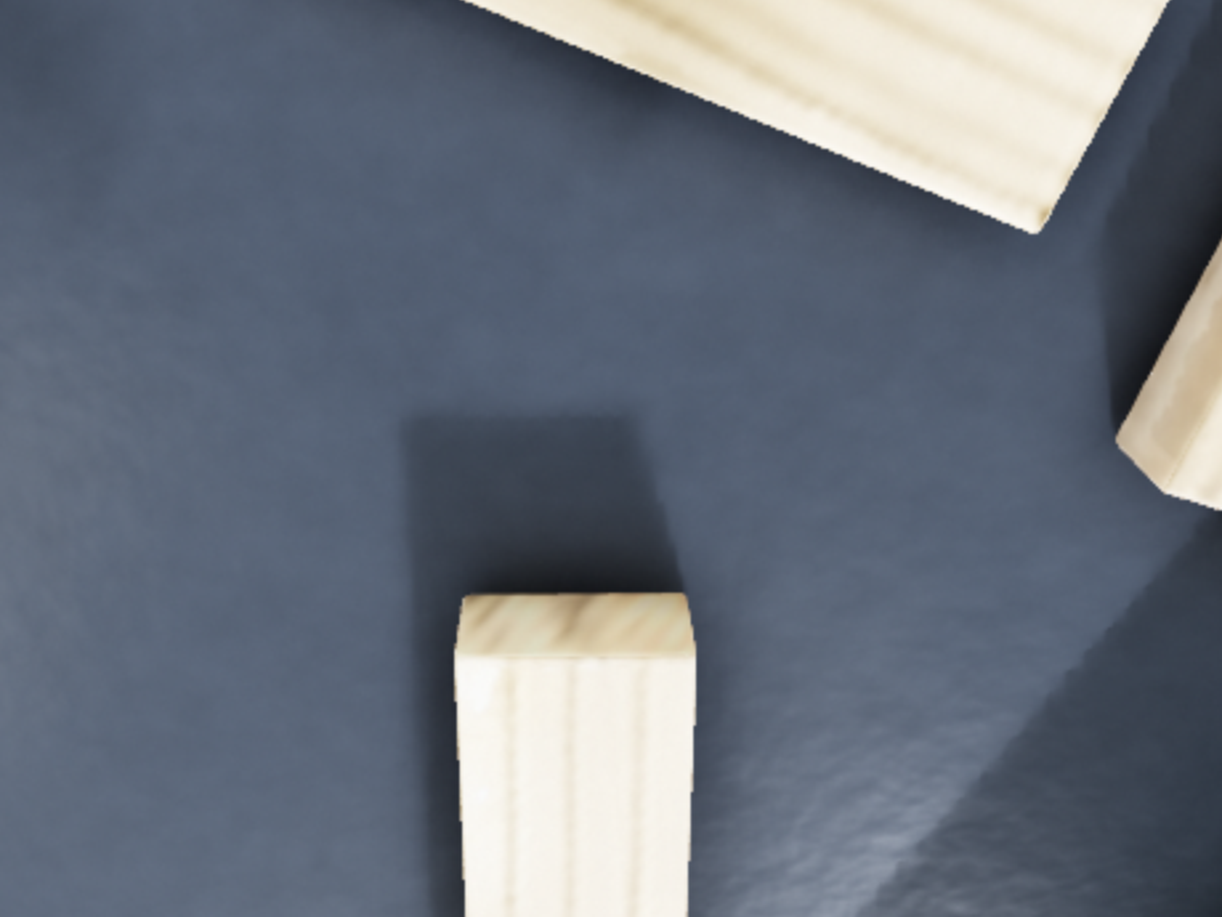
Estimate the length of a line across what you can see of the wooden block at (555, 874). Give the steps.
Real size: about 2.1 cm
Endpoints: (464, 874), (687, 874)
Apparent size = 687 - 464 = 223 px
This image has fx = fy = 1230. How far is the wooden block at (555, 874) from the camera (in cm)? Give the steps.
Distance = focal length * real size / apparent size = 1230 * 2.1 / 223 = 11.6 cm
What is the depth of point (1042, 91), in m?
0.090
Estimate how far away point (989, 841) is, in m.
0.129
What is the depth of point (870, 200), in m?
0.104
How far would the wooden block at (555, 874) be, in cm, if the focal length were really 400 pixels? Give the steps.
Distance = focal length * real size / apparent size = 400 * 2.1 / 223 = 3.8 cm
